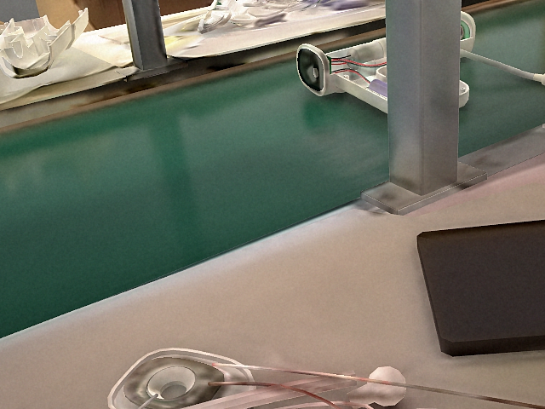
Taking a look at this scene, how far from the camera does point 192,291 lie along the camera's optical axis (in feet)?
1.12

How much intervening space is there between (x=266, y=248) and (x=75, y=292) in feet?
0.41

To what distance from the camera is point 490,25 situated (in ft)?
2.95

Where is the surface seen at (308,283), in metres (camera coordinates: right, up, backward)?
(0.018, -0.039, -0.337)

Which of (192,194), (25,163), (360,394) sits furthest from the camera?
(25,163)

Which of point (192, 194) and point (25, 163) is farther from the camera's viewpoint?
point (25, 163)

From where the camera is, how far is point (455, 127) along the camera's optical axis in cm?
40.5

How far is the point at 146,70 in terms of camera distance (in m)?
0.76

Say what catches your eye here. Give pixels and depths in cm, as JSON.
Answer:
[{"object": "white assembly", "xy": [362, 64], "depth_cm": 69.8}, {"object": "loose components", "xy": [277, 394], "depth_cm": 24.8}]

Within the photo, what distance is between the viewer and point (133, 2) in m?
0.73

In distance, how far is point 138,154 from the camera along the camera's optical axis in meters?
0.61

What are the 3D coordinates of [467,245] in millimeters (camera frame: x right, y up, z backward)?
(98, -21, -337)

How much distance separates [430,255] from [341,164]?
21.5 cm

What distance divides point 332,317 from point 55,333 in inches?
5.18

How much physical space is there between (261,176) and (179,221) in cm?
8.7

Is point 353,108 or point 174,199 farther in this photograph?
point 353,108

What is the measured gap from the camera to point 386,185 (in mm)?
427

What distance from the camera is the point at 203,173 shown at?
552 mm
